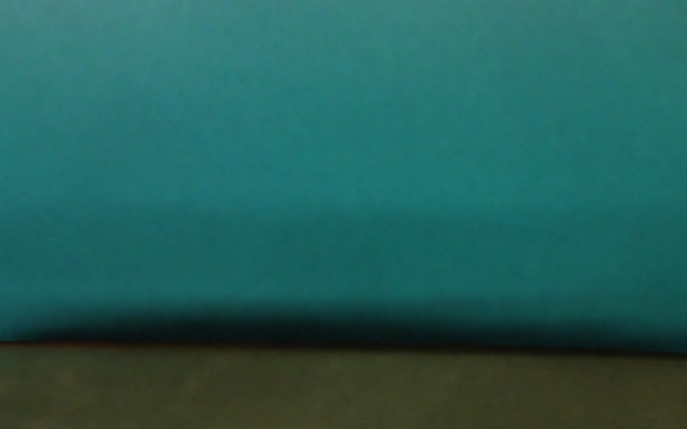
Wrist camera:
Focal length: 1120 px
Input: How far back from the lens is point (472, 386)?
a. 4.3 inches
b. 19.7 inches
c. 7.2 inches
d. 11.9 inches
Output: c
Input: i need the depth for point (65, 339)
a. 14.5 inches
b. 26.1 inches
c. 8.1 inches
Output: c
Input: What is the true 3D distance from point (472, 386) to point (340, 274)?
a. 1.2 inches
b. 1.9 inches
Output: a
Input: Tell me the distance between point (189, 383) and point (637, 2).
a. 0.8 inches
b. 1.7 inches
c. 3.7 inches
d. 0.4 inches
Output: c
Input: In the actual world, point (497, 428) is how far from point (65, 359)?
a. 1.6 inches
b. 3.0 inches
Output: b
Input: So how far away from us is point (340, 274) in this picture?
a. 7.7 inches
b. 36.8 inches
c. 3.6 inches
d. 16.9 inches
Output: a
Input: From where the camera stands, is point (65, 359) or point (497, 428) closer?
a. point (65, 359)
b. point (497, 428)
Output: b
